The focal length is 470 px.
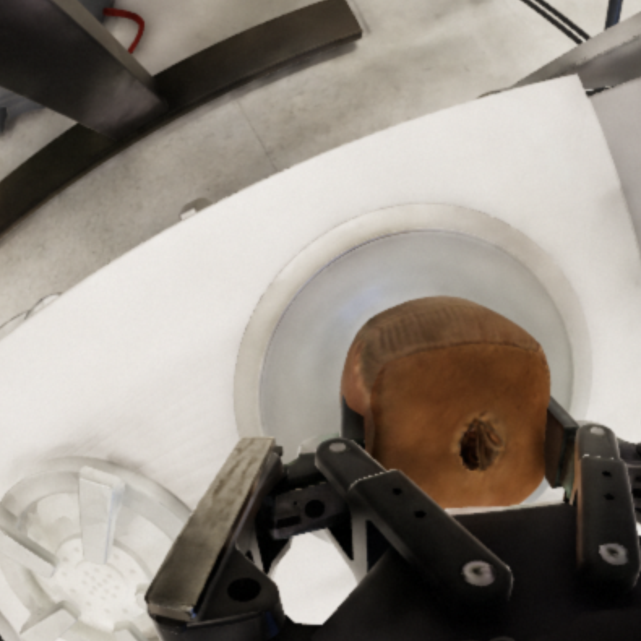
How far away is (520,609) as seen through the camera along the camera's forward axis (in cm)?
6.2

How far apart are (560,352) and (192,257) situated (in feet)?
0.559

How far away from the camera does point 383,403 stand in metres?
0.134

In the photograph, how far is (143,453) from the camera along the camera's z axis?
7.68 inches

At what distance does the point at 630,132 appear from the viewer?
0.161 meters

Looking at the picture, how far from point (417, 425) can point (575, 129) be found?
6.04 inches

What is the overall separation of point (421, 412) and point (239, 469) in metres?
0.057

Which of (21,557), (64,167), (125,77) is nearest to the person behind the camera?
(21,557)

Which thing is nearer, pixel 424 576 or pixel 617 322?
pixel 424 576

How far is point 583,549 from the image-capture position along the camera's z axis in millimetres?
67

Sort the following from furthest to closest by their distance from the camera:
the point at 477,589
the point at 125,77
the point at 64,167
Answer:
the point at 64,167 → the point at 125,77 → the point at 477,589

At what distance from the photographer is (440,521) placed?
0.079 m

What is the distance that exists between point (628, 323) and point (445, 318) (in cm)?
12.6

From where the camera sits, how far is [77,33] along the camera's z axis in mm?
289

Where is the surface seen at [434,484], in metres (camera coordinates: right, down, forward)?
(0.033, 0.047, 0.128)

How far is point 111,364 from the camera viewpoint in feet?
0.616

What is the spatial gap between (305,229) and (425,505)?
0.125 meters

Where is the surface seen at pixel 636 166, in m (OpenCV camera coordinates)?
(0.135, -0.073, 0.167)

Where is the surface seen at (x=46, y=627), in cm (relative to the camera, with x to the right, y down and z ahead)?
(-15.1, 15.3, 18.2)

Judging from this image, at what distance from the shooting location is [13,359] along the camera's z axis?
185mm

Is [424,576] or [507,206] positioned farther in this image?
[507,206]

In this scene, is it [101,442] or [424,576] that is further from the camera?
[101,442]

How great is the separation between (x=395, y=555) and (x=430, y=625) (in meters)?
0.020
